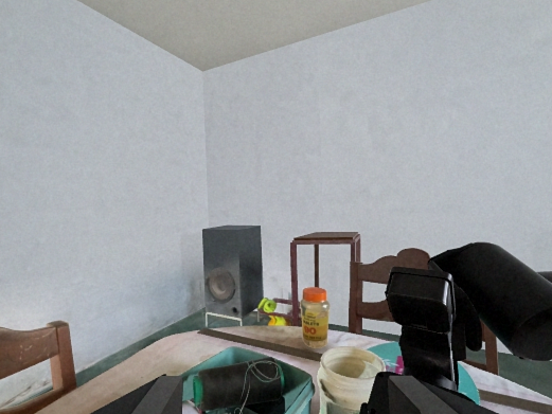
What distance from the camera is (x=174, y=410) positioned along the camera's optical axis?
69 mm

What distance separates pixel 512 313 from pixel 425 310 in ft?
0.45

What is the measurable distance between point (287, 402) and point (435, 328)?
0.26 metres

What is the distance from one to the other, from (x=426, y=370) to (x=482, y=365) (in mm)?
691

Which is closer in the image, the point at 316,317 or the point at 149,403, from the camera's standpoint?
the point at 149,403

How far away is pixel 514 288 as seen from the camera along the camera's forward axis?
0.32 m

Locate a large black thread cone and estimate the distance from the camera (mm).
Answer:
(218,382), 358 mm

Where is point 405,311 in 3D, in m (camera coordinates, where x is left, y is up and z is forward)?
(-0.105, -0.087, 0.252)

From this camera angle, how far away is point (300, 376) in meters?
0.40

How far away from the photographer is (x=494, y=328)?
0.33m

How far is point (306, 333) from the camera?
1.937 feet

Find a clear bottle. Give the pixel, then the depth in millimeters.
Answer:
[315, 326], 582 millimeters

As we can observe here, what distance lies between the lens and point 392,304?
25.4cm

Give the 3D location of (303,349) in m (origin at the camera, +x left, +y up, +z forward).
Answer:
(-0.050, -0.282, 0.583)

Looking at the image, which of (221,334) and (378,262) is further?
(378,262)

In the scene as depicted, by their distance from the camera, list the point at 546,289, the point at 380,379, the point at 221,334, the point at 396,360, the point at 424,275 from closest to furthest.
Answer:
the point at 424,275, the point at 380,379, the point at 546,289, the point at 396,360, the point at 221,334

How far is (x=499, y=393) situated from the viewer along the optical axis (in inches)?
17.94

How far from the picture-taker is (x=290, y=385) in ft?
1.35

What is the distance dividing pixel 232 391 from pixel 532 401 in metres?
0.42
